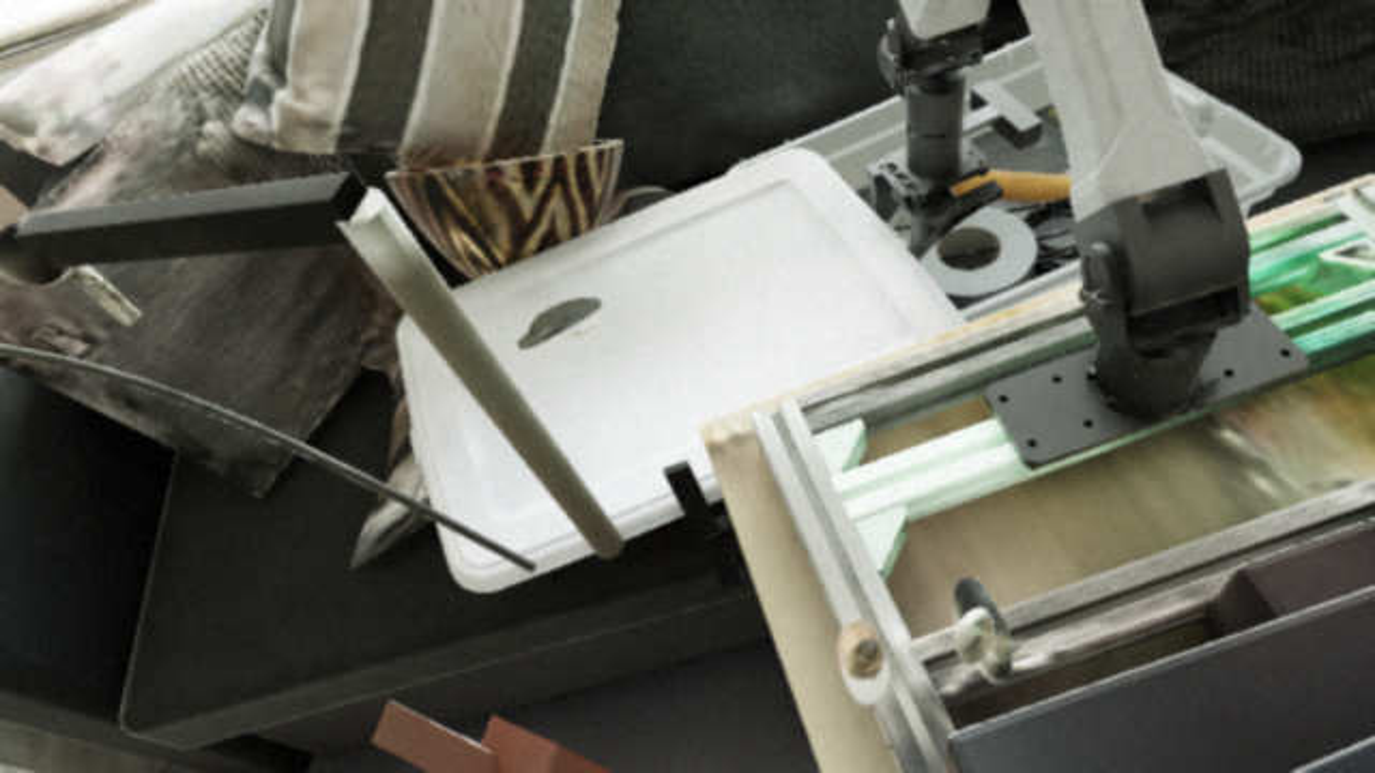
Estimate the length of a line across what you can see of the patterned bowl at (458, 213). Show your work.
True size: about 24.3 cm
Edges: (419, 227), (609, 199)
Size in the image = sqrt((609 - 419)^2 + (227 - 199)^2) = 192 px
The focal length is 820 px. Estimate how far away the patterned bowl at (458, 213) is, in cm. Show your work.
Distance from the camera = focal length * true size / size in the image = 820 * 24.3 / 192 = 103.8 cm
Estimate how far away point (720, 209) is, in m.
1.015
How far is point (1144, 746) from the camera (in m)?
0.393
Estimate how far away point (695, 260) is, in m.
0.982
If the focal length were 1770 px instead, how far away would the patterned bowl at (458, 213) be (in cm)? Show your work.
Distance from the camera = focal length * true size / size in the image = 1770 * 24.3 / 192 = 224.0 cm
